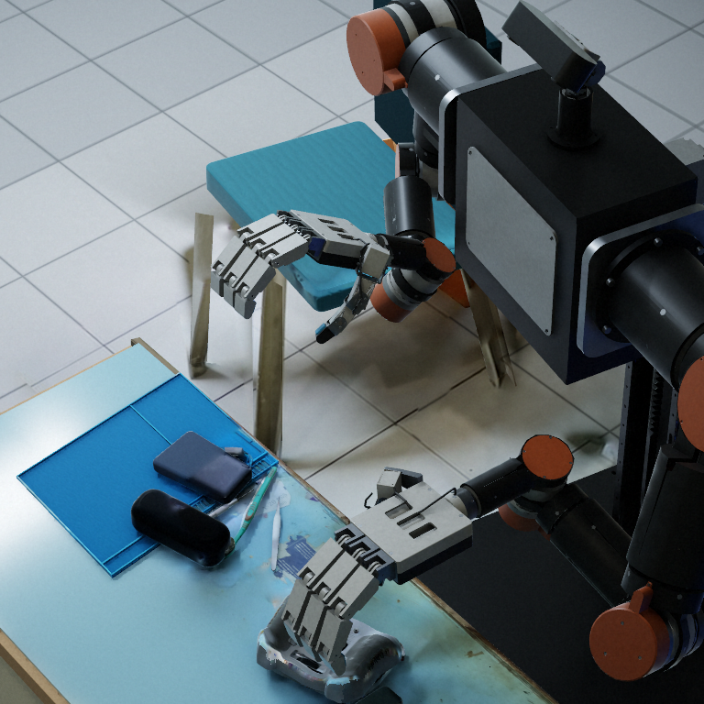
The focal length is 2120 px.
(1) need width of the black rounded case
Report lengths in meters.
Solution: Around 0.06 m across.
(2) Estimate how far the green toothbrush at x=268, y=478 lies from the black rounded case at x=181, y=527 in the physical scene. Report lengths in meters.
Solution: It comes to 0.17 m.
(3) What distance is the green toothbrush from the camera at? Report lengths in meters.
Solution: The depth is 2.93 m.
